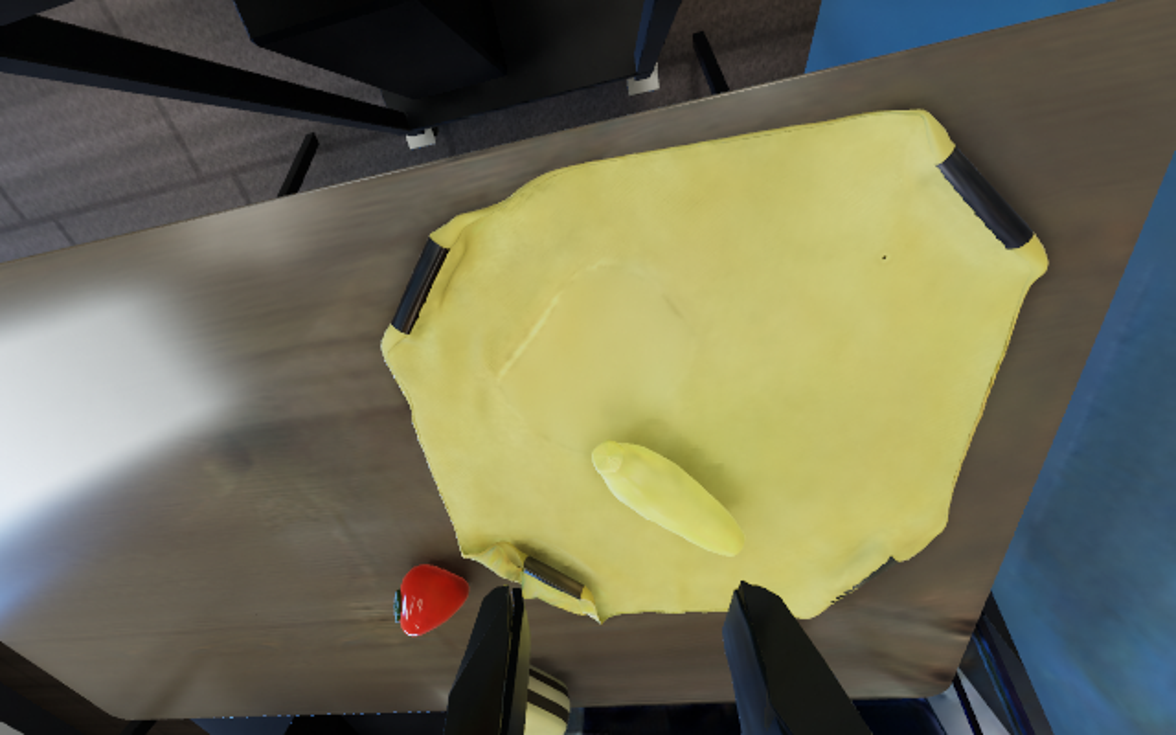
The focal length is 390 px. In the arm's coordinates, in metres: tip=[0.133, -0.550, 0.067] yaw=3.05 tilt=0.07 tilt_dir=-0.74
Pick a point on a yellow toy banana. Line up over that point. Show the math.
Yellow toy banana: at (678, 506)
Where the gripper would land: (621, 395)
Offset right in the image ≈ 0.030 m
Offset up in the image ≈ -0.044 m
Image right, in the arm's axes = (cos(yaw), sin(yaw)) = (cos(3.05), sin(3.05)) = (-0.996, 0.091)
Image up, in the arm's axes = (-sin(yaw), cos(yaw)) = (-0.091, -0.996)
Move = offset right × image right + offset up × image up = 0.030 × (-0.996, 0.091) + (-0.044) × (-0.091, -0.996) = (-0.026, 0.047) m
Goal = tip + move = (0.133, -0.550) + (-0.026, 0.047) = (0.107, -0.503) m
Length of the move = √((-0.026)² + 0.047²) = 0.054 m
Lined up already (within 0.02 m)? 0.054 ≥ 0.02, so no
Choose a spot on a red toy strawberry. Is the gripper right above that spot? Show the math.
Red toy strawberry: at (421, 610)
Where the gripper would land: (621, 395)
Offset right in the image ≈ -0.120 m
Offset up in the image ≈ -0.142 m
Image right, in the arm's axes = (cos(yaw), sin(yaw)) = (cos(3.05), sin(3.05)) = (-0.996, 0.091)
Image up, in the arm's axes = (-sin(yaw), cos(yaw)) = (-0.091, -0.996)
Move = offset right × image right + offset up × image up = -0.120 × (-0.996, 0.091) + (-0.142) × (-0.091, -0.996) = (0.132, 0.131) m
Goal = tip + move = (0.133, -0.550) + (0.132, 0.131) = (0.265, -0.419) m
Length of the move = √(0.132² + 0.131²) = 0.186 m
Lined up (within 0.02 m)? 0.186 ≥ 0.02, so no
